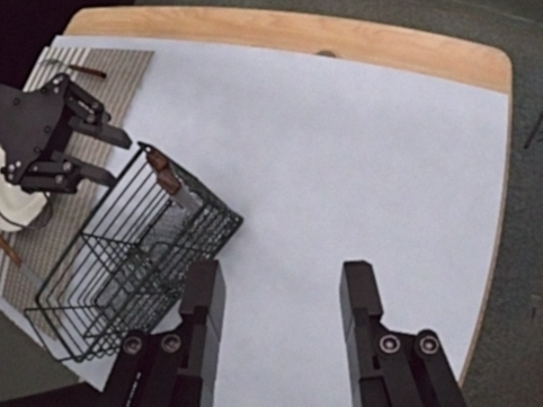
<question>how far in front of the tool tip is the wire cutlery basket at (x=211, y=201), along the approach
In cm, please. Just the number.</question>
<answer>15.1</answer>
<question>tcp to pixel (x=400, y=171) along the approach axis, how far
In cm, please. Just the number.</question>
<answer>23.2</answer>
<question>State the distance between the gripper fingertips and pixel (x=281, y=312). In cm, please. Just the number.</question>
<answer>27.8</answer>
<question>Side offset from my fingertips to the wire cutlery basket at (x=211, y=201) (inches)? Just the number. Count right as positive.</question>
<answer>-2.3</answer>
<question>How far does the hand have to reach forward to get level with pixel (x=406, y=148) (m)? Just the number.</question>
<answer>0.253</answer>
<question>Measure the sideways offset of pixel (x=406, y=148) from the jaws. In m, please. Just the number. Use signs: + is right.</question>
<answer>0.138</answer>
